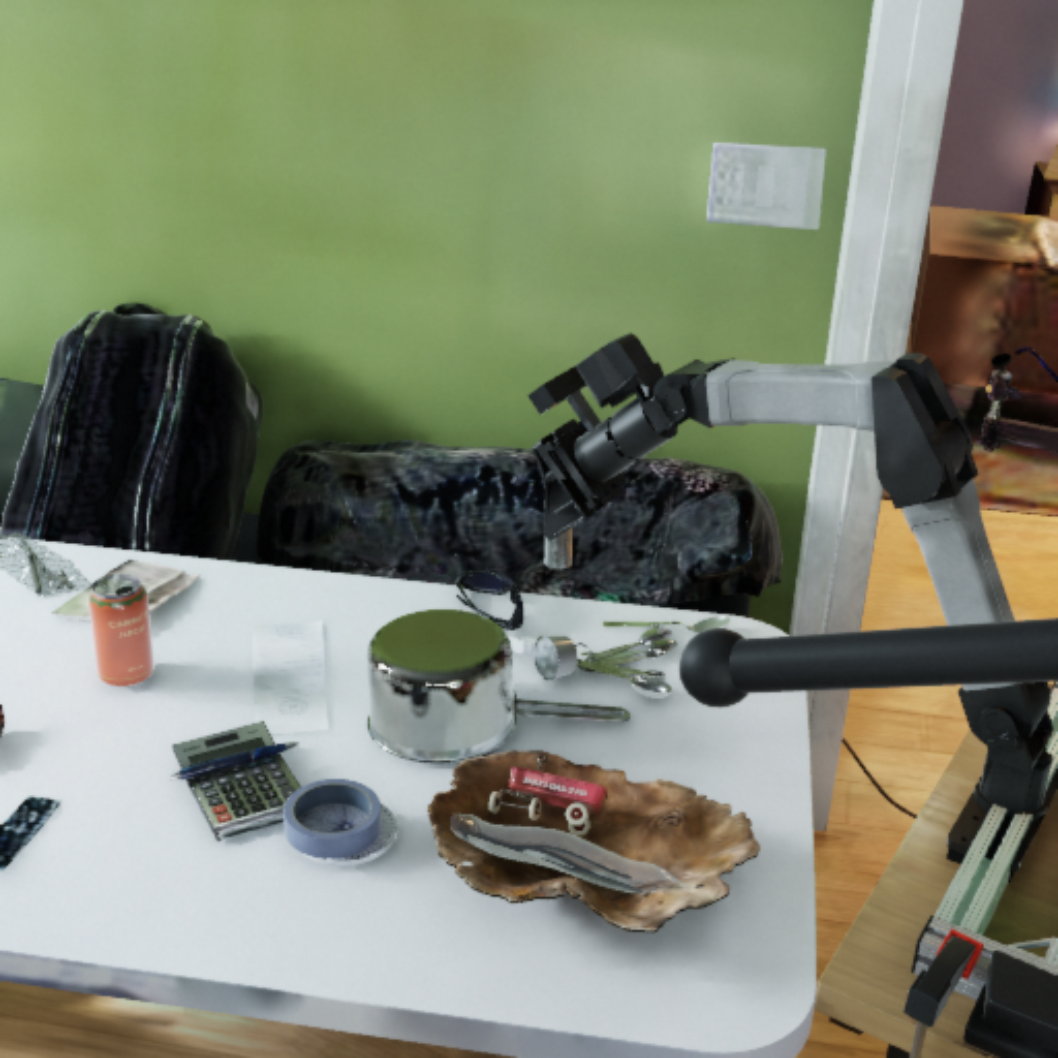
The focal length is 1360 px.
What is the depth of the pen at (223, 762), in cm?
141.2
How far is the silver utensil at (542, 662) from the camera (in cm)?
162.5
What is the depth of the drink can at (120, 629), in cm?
157.9
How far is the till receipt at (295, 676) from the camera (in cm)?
159.3
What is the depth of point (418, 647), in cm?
148.4
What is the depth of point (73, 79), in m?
2.262
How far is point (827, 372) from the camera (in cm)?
130.9
